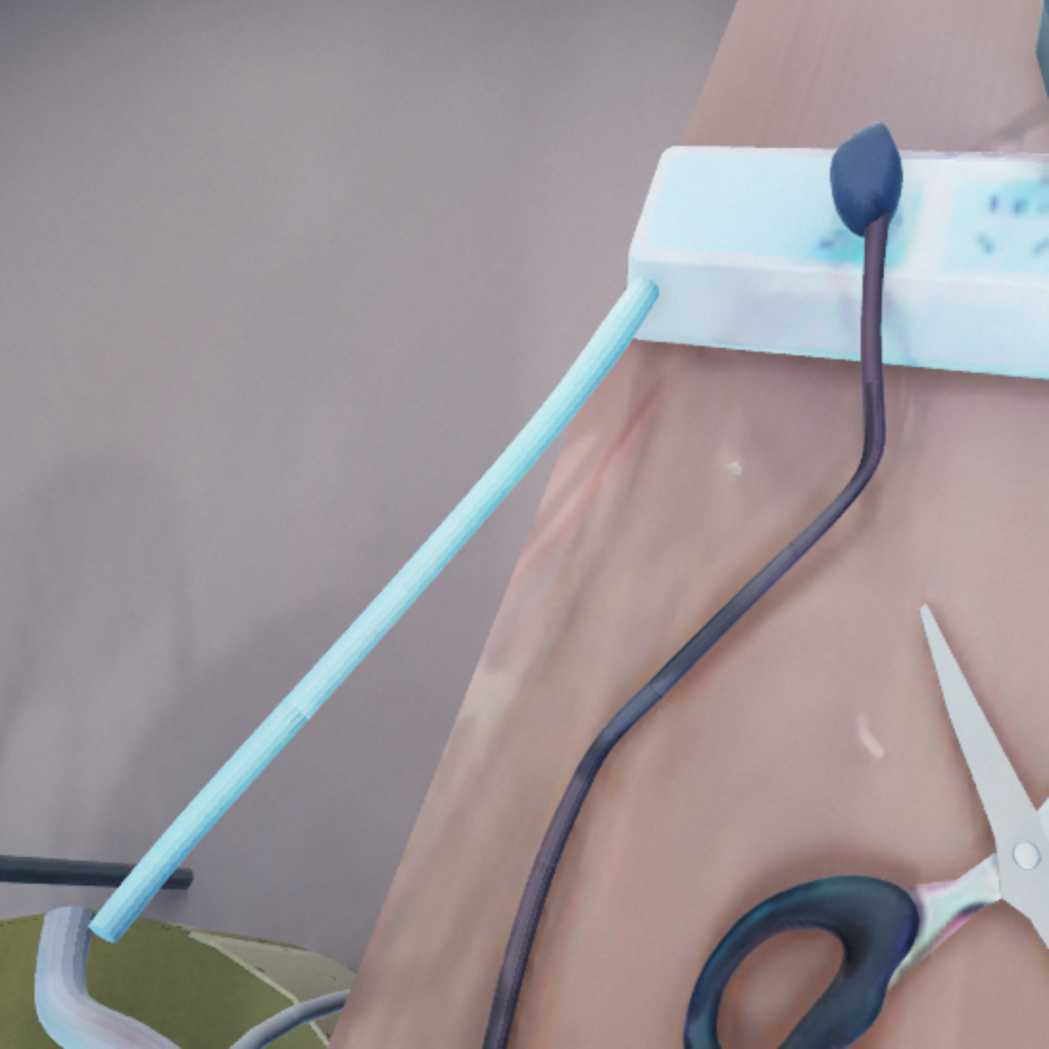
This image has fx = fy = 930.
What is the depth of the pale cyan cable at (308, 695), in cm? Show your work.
True size ≈ 19.2 cm
Edges: (103, 937), (656, 286)
Size in pixels = √((656 - 103)² + (937 - 286)²) = 854 px
Distance = focal length × true size / size in pixels = 930 × 19.2 / 854 = 20.9 cm
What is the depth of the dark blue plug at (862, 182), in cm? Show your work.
True size ≈ 1.9 cm
Edges: (831, 198), (900, 164)
Size in pixels = √((900 - 831)² + (198 - 164)²) = 77 px
Distance = focal length × true size / size in pixels = 930 × 1.9 / 77 = 22.9 cm
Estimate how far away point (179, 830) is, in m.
0.15
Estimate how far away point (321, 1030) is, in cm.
58.1
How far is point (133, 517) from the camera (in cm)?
133.9
